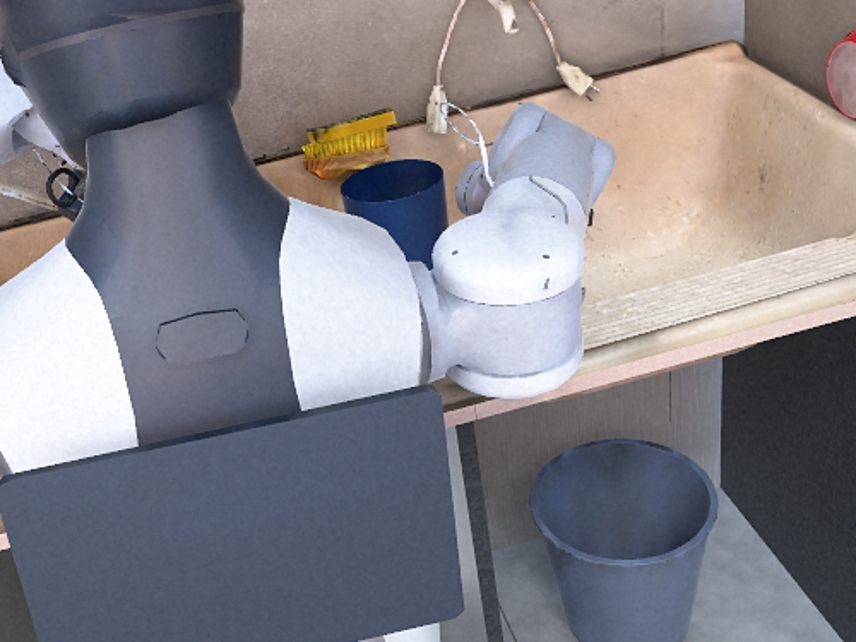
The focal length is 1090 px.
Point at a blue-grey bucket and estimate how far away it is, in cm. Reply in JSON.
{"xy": [608, 572], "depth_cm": 166.5}
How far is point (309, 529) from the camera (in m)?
0.68
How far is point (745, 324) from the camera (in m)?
1.09
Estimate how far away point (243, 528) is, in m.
0.67
